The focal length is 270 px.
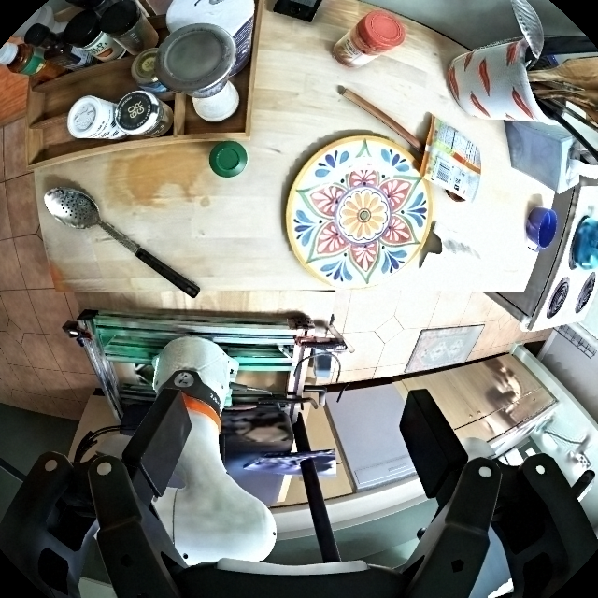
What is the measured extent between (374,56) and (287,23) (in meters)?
0.144

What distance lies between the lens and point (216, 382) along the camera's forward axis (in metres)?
0.449

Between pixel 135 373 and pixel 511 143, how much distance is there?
3.384 ft

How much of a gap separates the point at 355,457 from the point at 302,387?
44.20 inches

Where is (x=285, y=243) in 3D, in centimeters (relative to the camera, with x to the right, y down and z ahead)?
(-2.2, -9.0, 42.9)

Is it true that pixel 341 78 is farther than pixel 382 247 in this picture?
No

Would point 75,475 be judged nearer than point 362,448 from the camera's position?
Yes

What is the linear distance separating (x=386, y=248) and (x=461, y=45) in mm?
459

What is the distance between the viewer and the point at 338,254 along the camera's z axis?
0.449 metres

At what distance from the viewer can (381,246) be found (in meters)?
0.457

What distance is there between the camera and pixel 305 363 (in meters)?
0.591

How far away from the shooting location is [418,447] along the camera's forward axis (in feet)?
0.253

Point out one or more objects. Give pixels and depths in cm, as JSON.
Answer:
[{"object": "white utensil crock", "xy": [479, 93], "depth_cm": 27.2}, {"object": "white shaker canister", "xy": [96, 114], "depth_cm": 18.1}, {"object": "colourful patterned plate", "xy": [354, 193], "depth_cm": 40.1}]

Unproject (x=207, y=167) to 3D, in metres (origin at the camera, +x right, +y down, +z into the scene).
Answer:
(-0.133, -0.192, 0.345)

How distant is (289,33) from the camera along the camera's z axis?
0.256 metres

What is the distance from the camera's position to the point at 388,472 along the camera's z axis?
1.299 m

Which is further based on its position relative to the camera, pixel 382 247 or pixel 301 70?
pixel 382 247

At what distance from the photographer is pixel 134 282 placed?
406 mm
